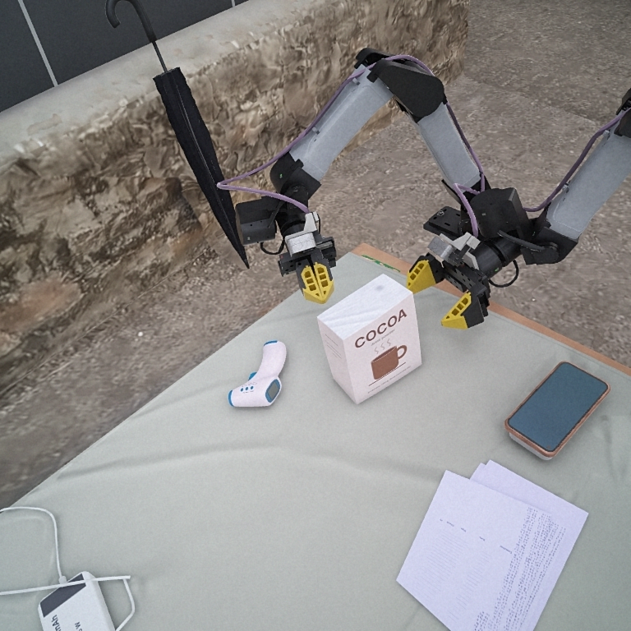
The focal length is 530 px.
distance from camera to the phone @ (558, 414): 76.8 centimeters
d(the white food box @ (375, 334), the phone @ (558, 414)): 28.9 centimeters
the black umbrella @ (171, 94) depth value: 146.5 centimeters
the black umbrella @ (171, 94) / the white paper sheets @ (477, 544) distance: 134.5 centimeters
point (285, 208) distance from point (513, 173): 149.9 centimeters
